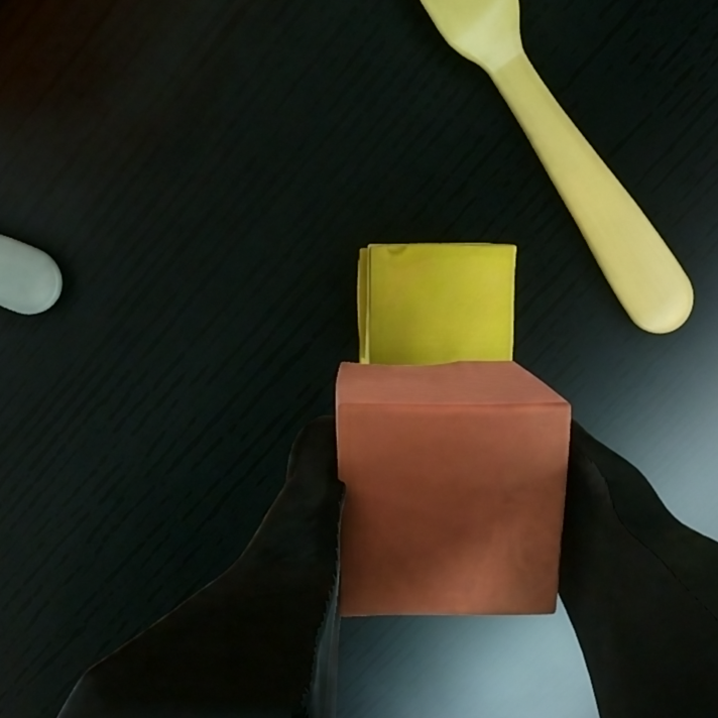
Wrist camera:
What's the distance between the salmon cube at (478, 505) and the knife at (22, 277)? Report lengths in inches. 6.8 inches
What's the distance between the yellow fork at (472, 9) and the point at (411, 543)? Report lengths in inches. 6.3 inches
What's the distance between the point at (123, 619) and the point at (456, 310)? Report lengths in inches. 7.0 inches
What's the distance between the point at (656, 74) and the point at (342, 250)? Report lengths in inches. 4.5 inches
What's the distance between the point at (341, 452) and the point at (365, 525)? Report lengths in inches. 0.5 inches
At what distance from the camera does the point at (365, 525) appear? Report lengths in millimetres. 97 millimetres
